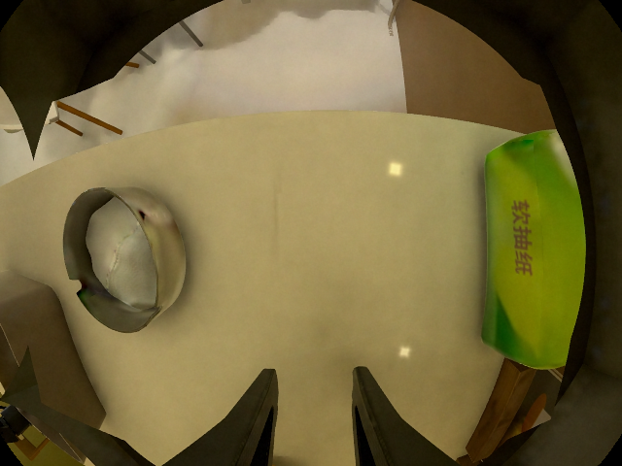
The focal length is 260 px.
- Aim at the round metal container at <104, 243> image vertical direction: up
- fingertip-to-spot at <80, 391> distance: 25.0 cm
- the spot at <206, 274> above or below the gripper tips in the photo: above
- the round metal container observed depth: 12.3 cm
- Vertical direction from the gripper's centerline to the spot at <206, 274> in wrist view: up
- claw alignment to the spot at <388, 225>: right: 3.7 cm; up: 4.5 cm
